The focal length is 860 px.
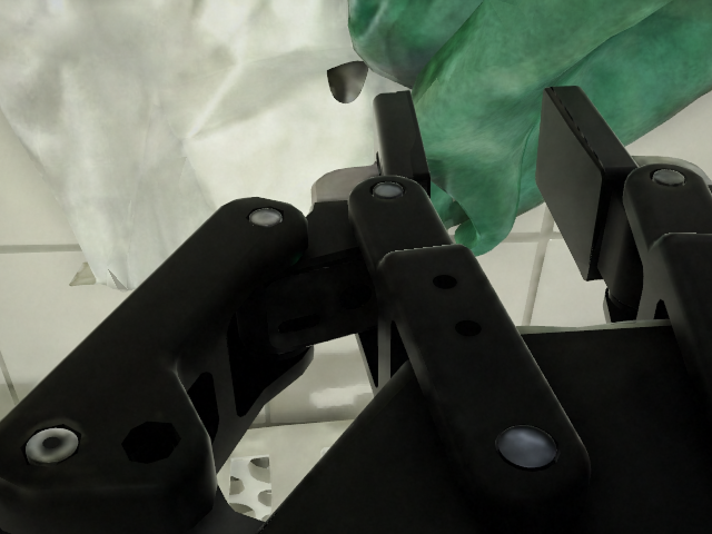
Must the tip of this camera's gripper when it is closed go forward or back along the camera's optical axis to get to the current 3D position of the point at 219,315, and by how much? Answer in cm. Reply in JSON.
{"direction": "back", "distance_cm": 6.5}

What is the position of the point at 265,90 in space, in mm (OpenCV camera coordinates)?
(-29, -56, 274)

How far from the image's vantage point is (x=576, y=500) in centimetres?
7.7

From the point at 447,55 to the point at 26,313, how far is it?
210 mm

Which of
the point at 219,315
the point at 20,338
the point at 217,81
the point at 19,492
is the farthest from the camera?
the point at 20,338

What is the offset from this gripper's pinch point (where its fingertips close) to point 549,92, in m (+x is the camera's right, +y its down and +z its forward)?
(0.013, -0.006, -0.009)

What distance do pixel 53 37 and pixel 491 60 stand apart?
13.3 centimetres

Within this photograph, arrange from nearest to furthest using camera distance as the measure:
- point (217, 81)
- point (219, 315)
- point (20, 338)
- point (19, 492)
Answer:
point (19, 492), point (219, 315), point (217, 81), point (20, 338)

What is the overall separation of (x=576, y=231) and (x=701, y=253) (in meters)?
0.047

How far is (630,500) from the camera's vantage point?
0.083m

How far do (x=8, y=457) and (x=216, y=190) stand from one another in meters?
0.215

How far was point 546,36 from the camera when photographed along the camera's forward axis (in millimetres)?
213

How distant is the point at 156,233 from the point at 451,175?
0.099 metres

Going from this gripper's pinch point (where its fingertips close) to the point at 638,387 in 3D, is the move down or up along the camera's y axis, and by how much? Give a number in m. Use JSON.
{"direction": "down", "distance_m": 0.040}

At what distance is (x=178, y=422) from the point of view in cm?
9.0

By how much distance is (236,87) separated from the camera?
0.886 ft

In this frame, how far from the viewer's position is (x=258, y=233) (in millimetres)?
120

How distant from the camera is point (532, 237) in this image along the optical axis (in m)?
0.330

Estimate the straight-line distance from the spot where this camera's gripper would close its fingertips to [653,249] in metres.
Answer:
0.067

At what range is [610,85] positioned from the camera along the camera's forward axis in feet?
0.914

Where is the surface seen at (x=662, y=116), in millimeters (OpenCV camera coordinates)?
(100, -49, 285)

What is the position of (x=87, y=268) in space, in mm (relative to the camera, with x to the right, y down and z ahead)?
(-94, 1, 301)

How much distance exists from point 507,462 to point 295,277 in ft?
0.169

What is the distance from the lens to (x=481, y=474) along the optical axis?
0.078 metres

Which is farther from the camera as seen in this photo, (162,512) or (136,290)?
(136,290)

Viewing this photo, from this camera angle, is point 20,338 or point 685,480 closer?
point 685,480

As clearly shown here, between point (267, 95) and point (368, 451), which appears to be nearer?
point (368, 451)
